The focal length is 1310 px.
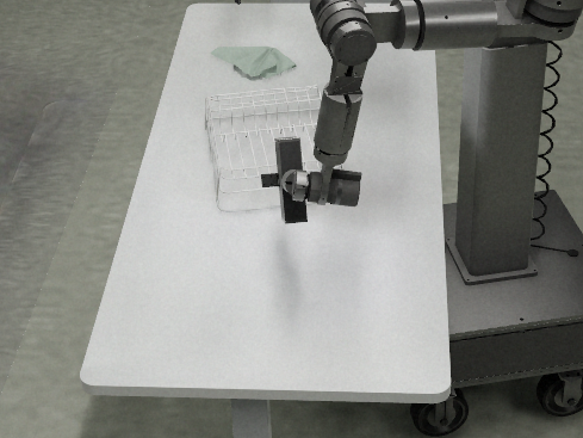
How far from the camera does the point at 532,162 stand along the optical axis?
305.8 cm

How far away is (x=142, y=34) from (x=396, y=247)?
8.942 feet

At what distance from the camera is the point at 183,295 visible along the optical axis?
2680mm

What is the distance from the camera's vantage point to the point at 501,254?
3200mm

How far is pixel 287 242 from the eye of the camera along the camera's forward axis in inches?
110.79

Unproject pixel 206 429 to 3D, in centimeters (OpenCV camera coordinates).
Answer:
(-22.1, 54.7, 343.9)

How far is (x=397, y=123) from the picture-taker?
319.5 cm

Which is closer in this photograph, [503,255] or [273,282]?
[273,282]

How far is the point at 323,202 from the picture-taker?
240.5 cm

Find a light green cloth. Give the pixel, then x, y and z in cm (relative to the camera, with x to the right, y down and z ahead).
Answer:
(248, 57), at (-11.3, -42.4, 345.7)

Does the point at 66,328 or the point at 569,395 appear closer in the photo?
the point at 569,395

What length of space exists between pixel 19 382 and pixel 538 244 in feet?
4.751

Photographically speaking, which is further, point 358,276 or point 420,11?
point 358,276

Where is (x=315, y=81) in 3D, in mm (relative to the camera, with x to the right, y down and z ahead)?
(61, -353, 3374)

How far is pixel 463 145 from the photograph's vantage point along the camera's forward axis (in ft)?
10.265

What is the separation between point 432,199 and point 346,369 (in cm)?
58.9

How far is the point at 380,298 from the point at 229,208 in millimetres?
459

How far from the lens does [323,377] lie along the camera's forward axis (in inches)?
97.13
